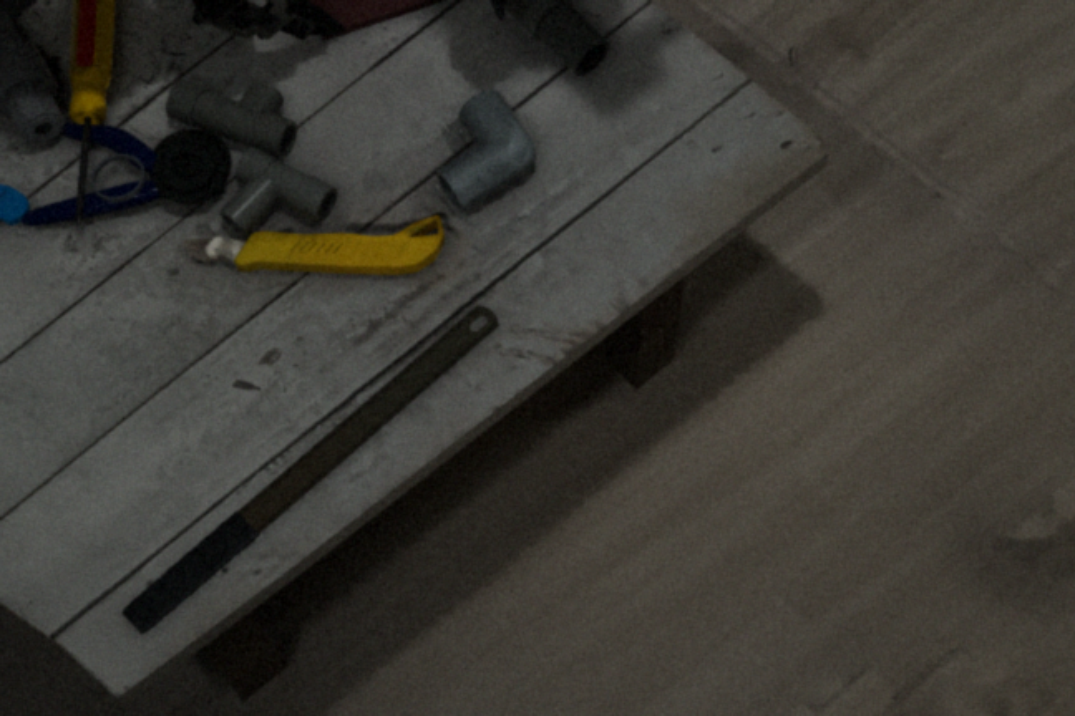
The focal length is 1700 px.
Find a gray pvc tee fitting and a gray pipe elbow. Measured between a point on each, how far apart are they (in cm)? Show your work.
Gray pvc tee fitting: pixel (272, 138), depth ≈ 100.5 cm
Gray pipe elbow: pixel (471, 174), depth ≈ 99.5 cm
Offset across the image ≈ 12.1 cm
Depth offset = 100.5 - 99.5 = 1.0 cm
Straight-line distance = √(offset across the image² + depth offset²) = √(12.1² + 1.0²) = 12.1 cm
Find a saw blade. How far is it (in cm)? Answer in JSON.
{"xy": [199, 569], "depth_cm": 91.8}
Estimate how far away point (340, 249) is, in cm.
98.9
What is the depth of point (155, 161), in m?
1.002
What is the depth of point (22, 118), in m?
0.996
